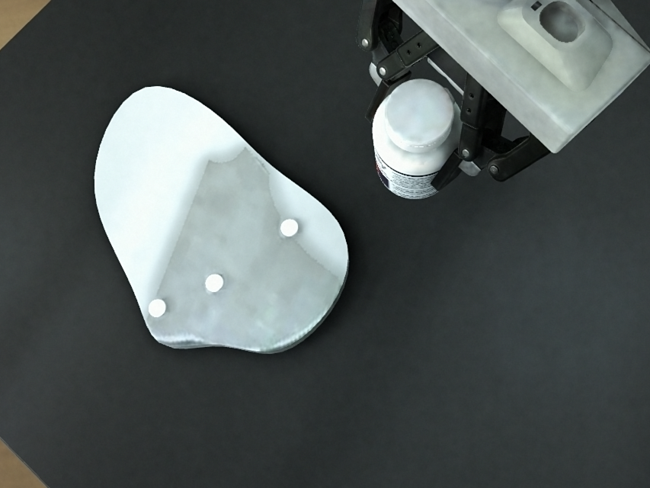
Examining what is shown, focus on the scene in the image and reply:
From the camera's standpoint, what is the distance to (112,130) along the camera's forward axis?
524 mm

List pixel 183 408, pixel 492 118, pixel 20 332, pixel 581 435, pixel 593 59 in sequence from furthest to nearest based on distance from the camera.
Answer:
pixel 20 332 > pixel 183 408 > pixel 581 435 > pixel 492 118 > pixel 593 59

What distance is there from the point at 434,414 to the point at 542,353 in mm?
90

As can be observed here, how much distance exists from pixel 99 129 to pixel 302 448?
32.3 cm

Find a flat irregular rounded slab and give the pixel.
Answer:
[211,198]

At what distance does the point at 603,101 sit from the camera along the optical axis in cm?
18.4

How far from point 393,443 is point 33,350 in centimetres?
28.9

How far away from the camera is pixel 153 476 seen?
1.470 feet

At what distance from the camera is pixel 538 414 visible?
432mm

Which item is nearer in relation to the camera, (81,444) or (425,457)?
(425,457)

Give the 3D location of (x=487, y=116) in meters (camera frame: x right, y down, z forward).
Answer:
(0.086, -0.068, 0.323)

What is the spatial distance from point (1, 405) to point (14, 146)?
0.223 meters

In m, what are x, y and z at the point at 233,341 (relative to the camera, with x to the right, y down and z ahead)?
(-0.068, 0.073, 0.458)

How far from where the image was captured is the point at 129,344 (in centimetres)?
48.0

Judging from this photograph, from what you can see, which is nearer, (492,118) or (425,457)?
(492,118)

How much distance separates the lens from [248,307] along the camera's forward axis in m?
0.465

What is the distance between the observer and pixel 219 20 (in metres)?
0.562

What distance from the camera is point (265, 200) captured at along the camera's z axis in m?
0.490
